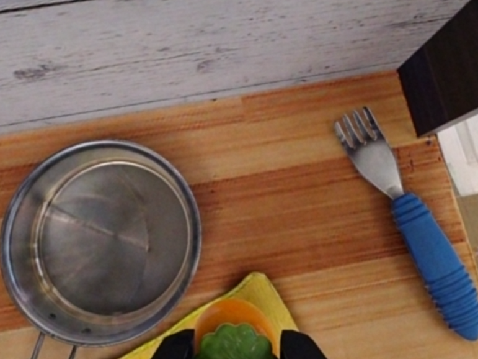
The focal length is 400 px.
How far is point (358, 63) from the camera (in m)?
0.233
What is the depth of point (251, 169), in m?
0.241
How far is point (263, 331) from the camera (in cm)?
15.9
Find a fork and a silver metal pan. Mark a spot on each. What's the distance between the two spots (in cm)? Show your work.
Fork: pixel (464, 304), depth: about 21.0 cm
Silver metal pan: pixel (115, 276), depth: about 22.5 cm
Offset in the image plane: about 18.6 cm
Depth offset = 22.5 - 21.0 = 1.5 cm
Distance = sqrt(offset in the image plane^2 + depth offset^2) = sqrt(18.6^2 + 1.5^2) = 18.7 cm
